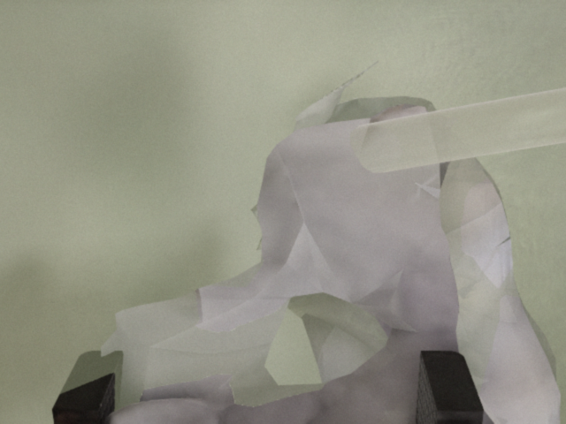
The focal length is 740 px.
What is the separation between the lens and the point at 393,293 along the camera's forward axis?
6.12 inches

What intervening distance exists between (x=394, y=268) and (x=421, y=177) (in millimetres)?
20

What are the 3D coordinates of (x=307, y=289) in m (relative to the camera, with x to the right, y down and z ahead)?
(0.005, 0.016, 0.156)

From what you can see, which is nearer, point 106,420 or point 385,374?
point 106,420

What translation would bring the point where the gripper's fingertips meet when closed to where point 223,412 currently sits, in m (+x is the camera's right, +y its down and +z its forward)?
(-0.009, 0.004, 0.006)

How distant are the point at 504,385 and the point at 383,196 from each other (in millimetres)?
73

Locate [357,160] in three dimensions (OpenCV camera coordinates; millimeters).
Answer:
(15, -10, 146)

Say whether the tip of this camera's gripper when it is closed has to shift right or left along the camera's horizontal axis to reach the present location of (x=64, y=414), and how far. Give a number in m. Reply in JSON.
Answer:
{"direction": "left", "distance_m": 0.033}

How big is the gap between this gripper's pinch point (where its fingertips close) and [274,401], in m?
0.015

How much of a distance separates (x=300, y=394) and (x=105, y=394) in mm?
46

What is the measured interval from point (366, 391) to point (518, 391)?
56 mm

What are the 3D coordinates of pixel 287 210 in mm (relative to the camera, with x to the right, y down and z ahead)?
(1, 0, 146)

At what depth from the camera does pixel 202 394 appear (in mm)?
141

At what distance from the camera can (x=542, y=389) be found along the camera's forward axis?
0.622 ft

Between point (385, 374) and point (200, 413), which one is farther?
point (385, 374)

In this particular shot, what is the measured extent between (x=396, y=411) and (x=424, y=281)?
2.6 cm

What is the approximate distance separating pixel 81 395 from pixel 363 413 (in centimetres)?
5.6

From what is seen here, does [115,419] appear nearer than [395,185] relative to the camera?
Yes

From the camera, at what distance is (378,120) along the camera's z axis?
5.92 inches

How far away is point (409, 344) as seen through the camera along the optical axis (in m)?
0.155

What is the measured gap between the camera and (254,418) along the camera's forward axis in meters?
0.147

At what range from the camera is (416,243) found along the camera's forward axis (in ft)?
0.499

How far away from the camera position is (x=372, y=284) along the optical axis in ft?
0.513

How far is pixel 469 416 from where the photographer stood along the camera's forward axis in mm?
120
